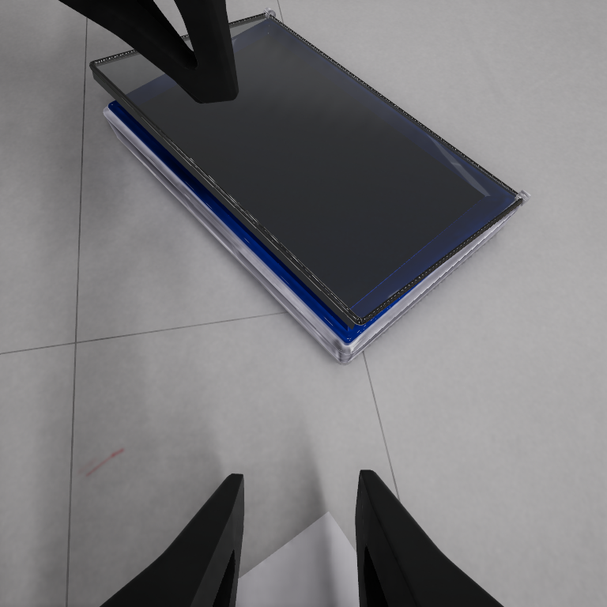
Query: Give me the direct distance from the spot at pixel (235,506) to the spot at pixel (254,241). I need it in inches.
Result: Around 3.5 inches.
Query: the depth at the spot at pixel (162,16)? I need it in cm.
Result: I'd estimate 15.3 centimeters.
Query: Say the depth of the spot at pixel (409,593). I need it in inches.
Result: Close to 2.4 inches.
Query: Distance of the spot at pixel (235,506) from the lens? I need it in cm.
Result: Estimated at 9.1 centimeters.
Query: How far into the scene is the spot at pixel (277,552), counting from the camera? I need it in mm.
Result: Looks like 131 millimeters.
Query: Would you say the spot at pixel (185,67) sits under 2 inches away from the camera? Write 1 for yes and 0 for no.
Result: 0
